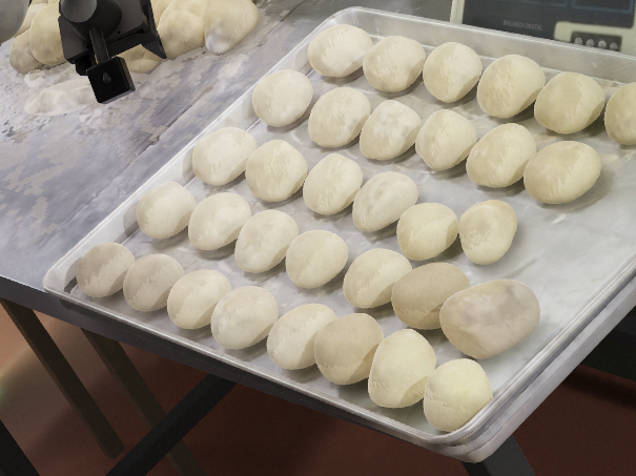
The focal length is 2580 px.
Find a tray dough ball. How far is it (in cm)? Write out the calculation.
Location: (339, 52)
Edge pixels: (313, 68), (366, 32)
Span in pixels = sqrt((366 - 313)^2 + (68 - 32)^2) = 64 px
Real span: about 6.7 cm
Depth = focal length * real span / span in pixels = 2580 * 6.7 / 64 = 270.1 cm
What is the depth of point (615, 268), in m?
2.181
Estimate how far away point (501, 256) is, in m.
2.279
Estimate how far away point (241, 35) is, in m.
2.919
